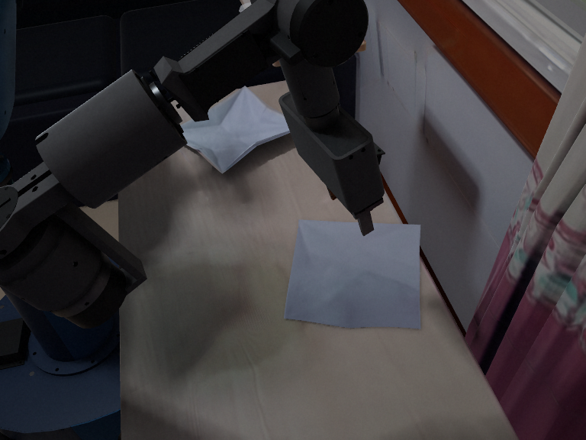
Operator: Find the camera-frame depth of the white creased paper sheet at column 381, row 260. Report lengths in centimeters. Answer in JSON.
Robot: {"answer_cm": 87.4}
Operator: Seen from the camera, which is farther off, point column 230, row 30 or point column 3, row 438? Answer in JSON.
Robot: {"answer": "point column 3, row 438"}
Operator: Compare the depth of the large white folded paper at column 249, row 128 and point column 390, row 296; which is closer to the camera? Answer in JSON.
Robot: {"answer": "point column 390, row 296"}
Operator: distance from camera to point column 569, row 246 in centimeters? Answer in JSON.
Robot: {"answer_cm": 68.3}
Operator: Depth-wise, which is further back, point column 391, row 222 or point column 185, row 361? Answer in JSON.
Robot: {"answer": "point column 391, row 222"}
